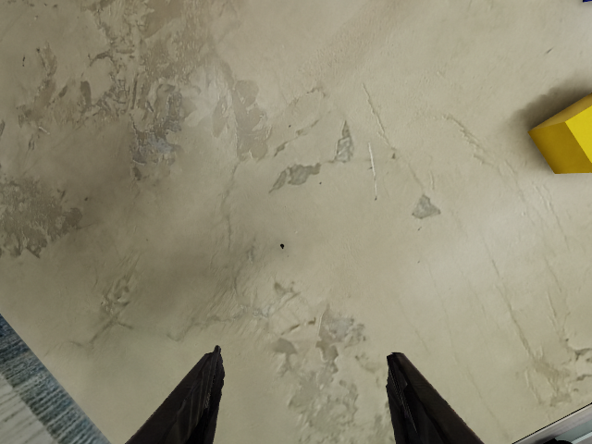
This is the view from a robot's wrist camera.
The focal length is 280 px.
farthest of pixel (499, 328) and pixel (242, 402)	Pixel (242, 402).
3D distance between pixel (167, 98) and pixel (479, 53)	22.0 centimetres.
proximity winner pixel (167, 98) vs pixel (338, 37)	Pixel (338, 37).
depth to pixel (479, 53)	17.6 centimetres.
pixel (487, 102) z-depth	17.9 centimetres.
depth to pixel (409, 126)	18.9 centimetres.
